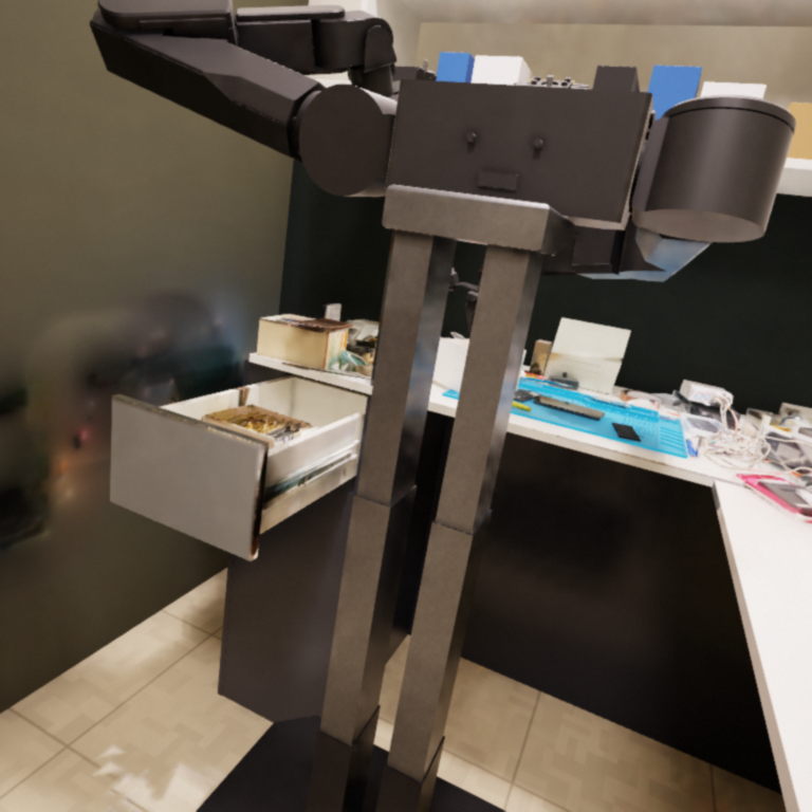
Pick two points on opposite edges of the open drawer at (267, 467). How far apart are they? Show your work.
Real size ≈ 44.8 cm
Opposite edges: (111, 464), (357, 470)
Size in pixels = √((357 − 111)² + (470 − 464)²) = 246 px
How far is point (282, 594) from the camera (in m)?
1.34
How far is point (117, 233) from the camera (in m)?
1.31
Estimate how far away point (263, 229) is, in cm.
176.3
